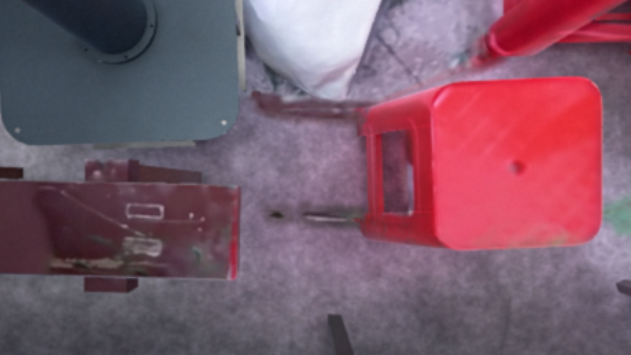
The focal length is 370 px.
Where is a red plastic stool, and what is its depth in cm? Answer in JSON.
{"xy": [475, 174], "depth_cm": 61.2}
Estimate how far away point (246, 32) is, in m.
1.015
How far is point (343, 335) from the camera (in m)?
0.937
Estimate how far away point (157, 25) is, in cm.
79.7
